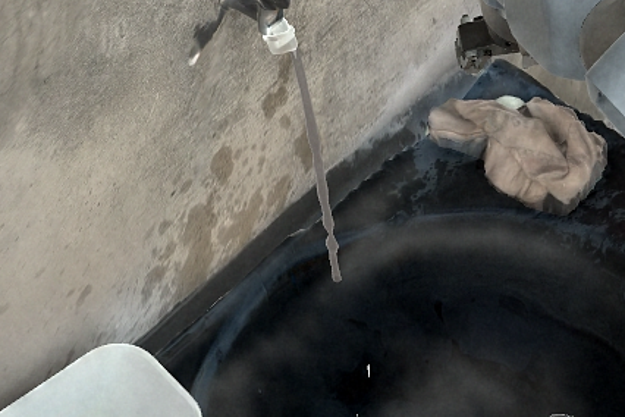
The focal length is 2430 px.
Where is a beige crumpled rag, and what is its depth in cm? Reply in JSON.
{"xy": [546, 159], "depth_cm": 220.5}
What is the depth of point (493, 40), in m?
2.076
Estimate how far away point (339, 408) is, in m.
2.209
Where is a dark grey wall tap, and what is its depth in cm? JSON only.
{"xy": [229, 2], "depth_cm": 192.2}
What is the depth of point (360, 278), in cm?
220.1
